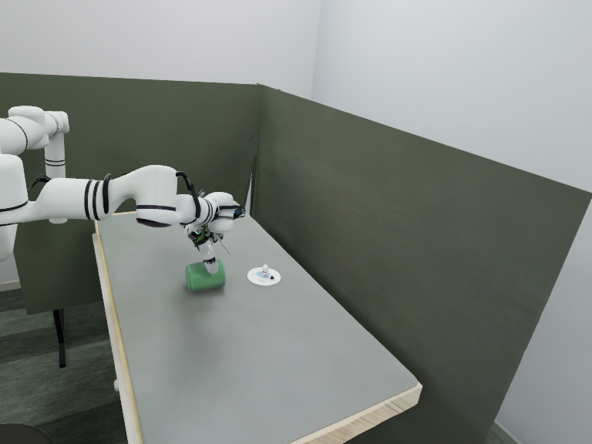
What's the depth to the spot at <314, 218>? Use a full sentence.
The camera sees the spot at <314, 218> at a depth of 5.4 feet.

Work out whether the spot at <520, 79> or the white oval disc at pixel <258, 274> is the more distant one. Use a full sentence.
Ranking the spot at <520, 79> and the white oval disc at pixel <258, 274> by depth, the farther comes out as the spot at <520, 79>.

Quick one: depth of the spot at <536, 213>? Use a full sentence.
The estimated depth of the spot at <536, 213> from the camera is 2.8 feet.

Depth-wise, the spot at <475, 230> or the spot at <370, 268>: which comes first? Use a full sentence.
Measured from the camera, the closer of the spot at <475, 230> and the spot at <370, 268> is the spot at <475, 230>.

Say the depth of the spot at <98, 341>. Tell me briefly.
The spot at <98, 341> sits 6.7 feet from the camera.

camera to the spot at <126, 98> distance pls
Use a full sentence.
The image puts the spot at <126, 98> at a depth of 5.5 feet.

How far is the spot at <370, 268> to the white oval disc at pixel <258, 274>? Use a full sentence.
The real-world distance between the spot at <370, 268> and the white oval disc at pixel <258, 274> is approximately 1.2 feet.

